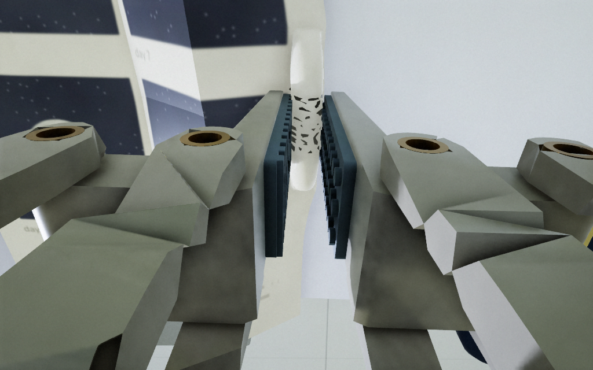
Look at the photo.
### What distance separates the spot at pixel (x=19, y=331) from the camera?
Approximately 0.015 m.

### What distance is the spot at pixel (x=587, y=110) from the camera at?
Approximately 0.121 m.

### How much farther into the scene does the spot at pixel (x=389, y=63) lie than the spot at pixel (x=479, y=177)?
Approximately 0.083 m.

### In the actual world, the spot at pixel (x=389, y=63) is how far from the spot at pixel (x=587, y=110)?
Approximately 0.078 m.

### How much extra depth does the spot at pixel (x=286, y=273) have over the spot at pixel (x=302, y=15)?
Approximately 0.054 m.

### For this image, determine the depth of the spot at pixel (x=371, y=352).
Approximately 0.045 m.

